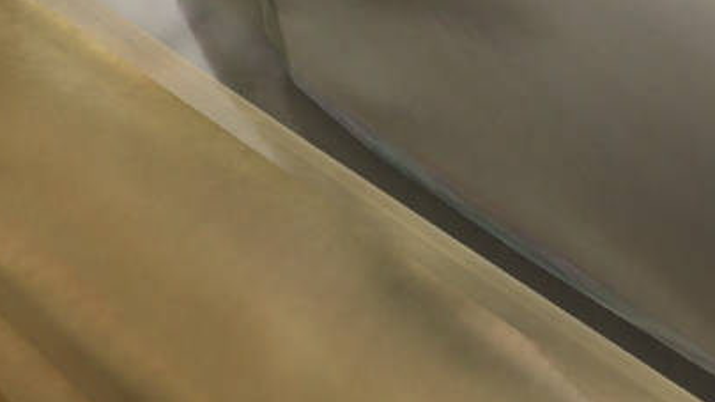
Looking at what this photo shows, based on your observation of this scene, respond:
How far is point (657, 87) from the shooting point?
0.080m

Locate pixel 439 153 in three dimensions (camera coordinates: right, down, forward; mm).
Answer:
(15, -9, 134)

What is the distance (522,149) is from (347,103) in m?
0.054

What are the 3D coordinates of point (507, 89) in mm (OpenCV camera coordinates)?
(20, -15, 95)

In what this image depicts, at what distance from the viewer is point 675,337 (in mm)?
129

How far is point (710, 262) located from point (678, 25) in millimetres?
27

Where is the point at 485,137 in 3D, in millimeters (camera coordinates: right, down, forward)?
(20, -10, 112)

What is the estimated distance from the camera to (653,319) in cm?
12.9

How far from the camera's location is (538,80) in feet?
0.295

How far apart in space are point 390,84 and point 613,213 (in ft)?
0.162

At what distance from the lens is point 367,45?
12.4 cm

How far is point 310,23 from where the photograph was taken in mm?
140

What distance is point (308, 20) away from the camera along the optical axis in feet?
0.457

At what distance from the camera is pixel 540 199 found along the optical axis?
0.372 feet

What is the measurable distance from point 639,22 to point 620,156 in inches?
0.62

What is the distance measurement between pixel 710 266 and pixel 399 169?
0.247 feet

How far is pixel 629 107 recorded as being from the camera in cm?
8.3
